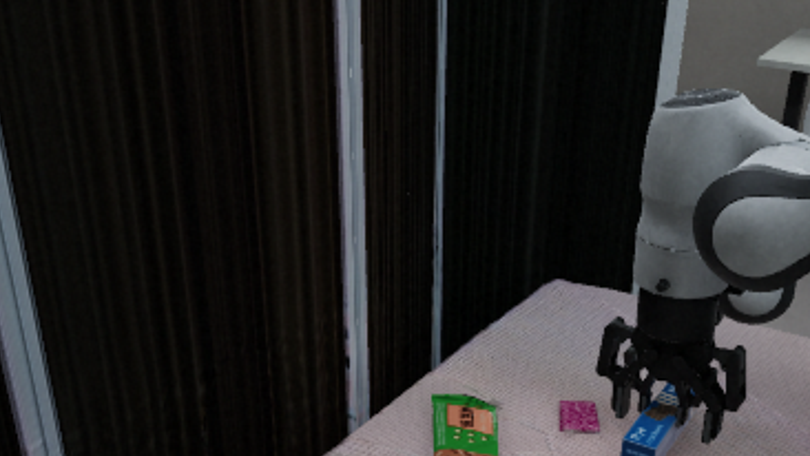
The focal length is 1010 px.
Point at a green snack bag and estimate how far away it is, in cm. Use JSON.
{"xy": [465, 432], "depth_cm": 150.7}
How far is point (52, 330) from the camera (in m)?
1.18
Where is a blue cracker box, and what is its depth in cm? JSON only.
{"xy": [653, 428], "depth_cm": 145.1}
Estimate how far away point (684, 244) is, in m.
0.90
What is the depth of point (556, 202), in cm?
207.1
